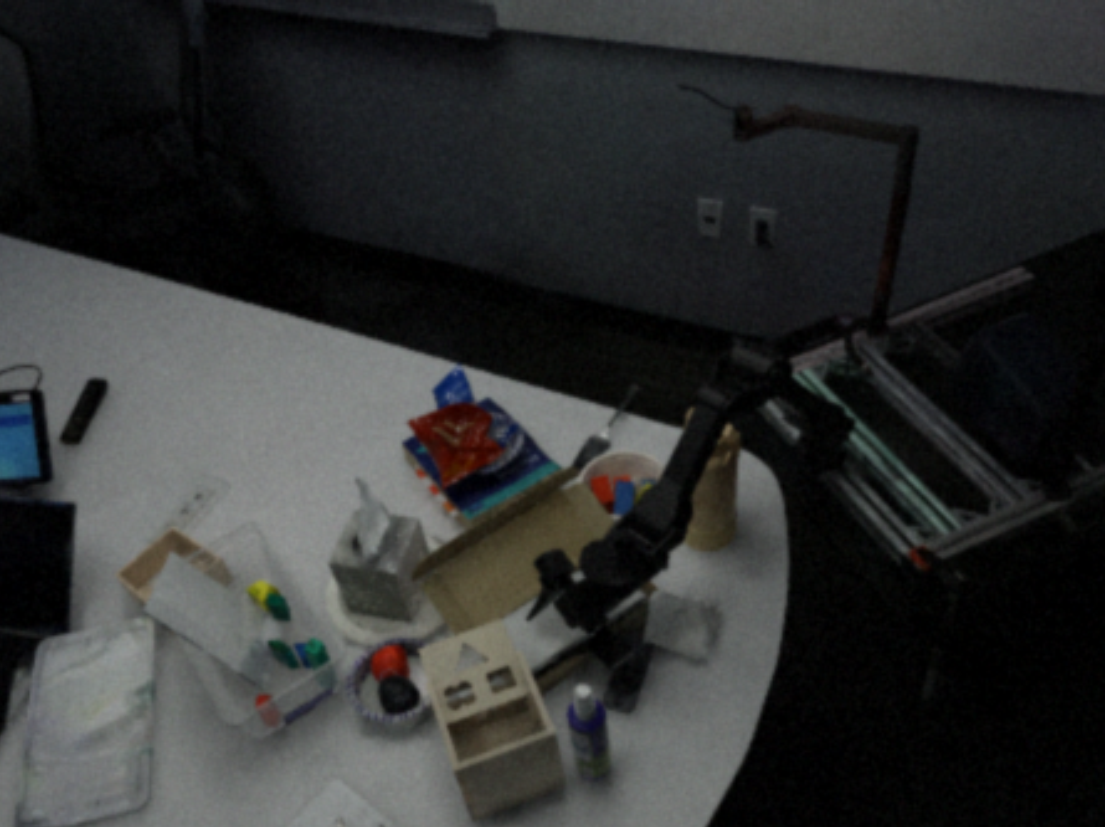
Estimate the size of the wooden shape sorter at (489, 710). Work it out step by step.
True span ~ 24.2 cm
Edge pixels: (462, 633), (522, 801)
Span in pixels = sqrt((522 - 462)**2 + (801 - 633)**2) = 178 px
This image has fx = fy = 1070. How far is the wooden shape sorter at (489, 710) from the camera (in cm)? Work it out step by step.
Depth = focal length * true span / span in pixels = 1070 * 24.2 / 178 = 145.5 cm
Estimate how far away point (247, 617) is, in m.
1.676
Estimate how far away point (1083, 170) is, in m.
2.342
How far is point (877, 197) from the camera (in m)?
2.628
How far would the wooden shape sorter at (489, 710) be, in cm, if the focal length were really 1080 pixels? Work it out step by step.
Depth = focal length * true span / span in pixels = 1080 * 24.2 / 178 = 146.8 cm
